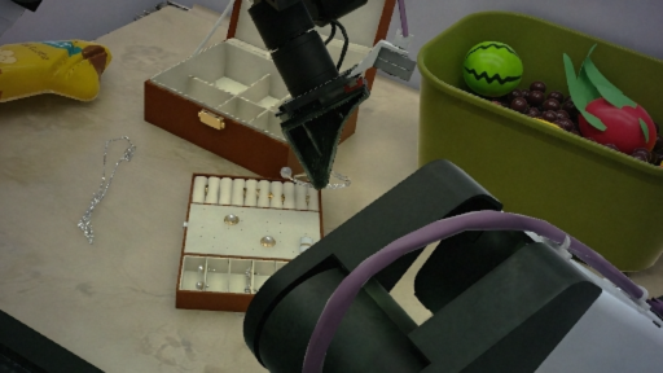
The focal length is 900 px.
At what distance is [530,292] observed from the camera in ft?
1.134

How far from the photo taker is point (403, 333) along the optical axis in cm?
35.8

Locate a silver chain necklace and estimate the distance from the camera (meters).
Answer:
(128, 150), 1.131 meters

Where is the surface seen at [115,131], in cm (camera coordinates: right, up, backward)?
(-27.9, 7.1, -116.7)

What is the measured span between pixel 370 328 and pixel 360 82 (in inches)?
23.44

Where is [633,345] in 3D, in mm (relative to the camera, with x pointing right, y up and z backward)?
(153, -80, -457)

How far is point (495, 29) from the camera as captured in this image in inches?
47.88

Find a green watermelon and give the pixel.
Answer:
(505, 69)

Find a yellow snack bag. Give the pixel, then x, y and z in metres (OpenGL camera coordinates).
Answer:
[79, 57], at (-0.330, 0.169, -1.183)

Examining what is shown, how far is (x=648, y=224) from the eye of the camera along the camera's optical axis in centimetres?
98.1

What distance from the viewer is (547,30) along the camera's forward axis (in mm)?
1200

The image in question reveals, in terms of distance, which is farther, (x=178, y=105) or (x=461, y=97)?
(x=178, y=105)

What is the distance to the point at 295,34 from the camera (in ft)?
3.055

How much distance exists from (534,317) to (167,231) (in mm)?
722

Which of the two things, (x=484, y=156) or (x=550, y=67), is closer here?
(x=484, y=156)

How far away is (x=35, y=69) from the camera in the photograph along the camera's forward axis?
1.117 meters

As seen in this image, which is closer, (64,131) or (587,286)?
(587,286)

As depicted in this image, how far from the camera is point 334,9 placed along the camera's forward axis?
951 mm

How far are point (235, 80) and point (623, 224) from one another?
588 millimetres

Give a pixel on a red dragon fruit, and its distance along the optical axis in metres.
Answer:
(617,112), 1.103 metres

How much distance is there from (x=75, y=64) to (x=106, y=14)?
0.322 meters
